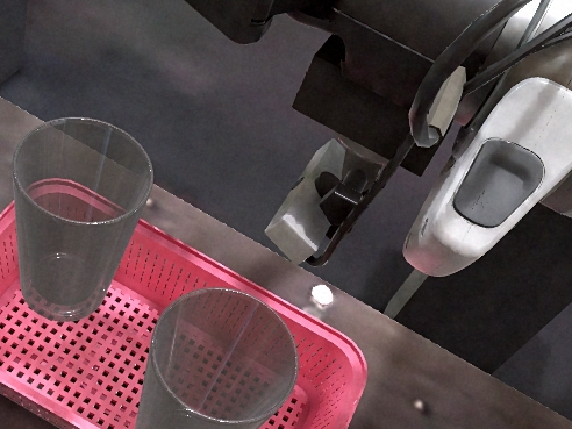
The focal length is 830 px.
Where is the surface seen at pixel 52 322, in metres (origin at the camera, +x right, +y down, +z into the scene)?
(-0.145, 0.067, 0.512)

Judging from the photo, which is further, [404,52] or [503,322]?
[503,322]

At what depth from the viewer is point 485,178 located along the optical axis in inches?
11.05

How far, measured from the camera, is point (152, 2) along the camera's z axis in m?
1.468

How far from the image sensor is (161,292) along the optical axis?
0.540 metres

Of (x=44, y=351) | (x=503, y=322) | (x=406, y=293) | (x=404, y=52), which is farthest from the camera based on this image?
(x=406, y=293)

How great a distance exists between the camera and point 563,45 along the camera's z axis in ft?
0.913

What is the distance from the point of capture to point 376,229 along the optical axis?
1.308 metres

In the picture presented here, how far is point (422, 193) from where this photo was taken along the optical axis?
4.556ft

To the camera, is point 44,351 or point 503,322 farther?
point 503,322

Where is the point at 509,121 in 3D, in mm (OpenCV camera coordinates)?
(75, -31, 281)

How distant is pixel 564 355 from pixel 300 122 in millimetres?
563

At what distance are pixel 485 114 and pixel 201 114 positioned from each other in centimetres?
107.8

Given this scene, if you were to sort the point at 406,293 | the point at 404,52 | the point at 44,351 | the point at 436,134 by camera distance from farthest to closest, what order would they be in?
the point at 406,293 → the point at 44,351 → the point at 404,52 → the point at 436,134

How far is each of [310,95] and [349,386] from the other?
22.9cm

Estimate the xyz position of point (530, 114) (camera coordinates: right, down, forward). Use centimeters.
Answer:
(8.2, -3.3, 28.0)

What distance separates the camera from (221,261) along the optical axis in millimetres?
584

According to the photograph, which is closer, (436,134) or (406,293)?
(436,134)

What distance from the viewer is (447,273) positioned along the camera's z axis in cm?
30.7

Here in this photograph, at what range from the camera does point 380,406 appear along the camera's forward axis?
0.552 metres

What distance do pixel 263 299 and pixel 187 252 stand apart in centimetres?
5.6

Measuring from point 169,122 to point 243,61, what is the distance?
0.710 feet

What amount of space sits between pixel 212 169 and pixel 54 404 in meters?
0.862
